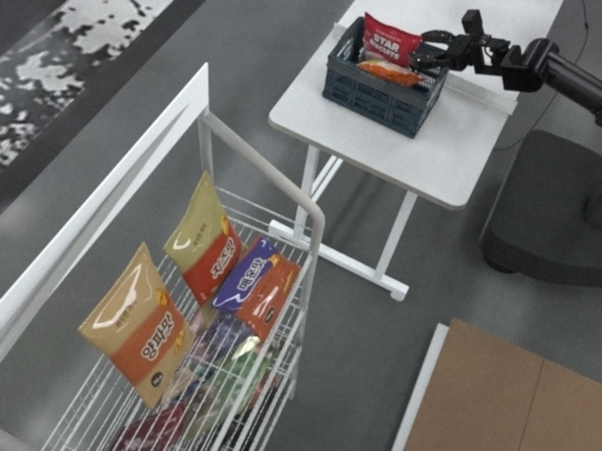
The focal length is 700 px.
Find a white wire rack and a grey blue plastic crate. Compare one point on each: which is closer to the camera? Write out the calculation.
White wire rack: pixel (57, 265), depth ≈ 101.0 cm
Grey blue plastic crate: pixel (363, 100), depth ≈ 205.1 cm
Comparison: 101.0 < 205.1
Closer: white wire rack
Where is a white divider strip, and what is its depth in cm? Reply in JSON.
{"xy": [474, 88], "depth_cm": 208.7}
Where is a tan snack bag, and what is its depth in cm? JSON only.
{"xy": [139, 324], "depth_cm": 125.5}
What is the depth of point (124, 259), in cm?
253.8
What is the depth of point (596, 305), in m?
2.63
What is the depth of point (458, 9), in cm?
232.7
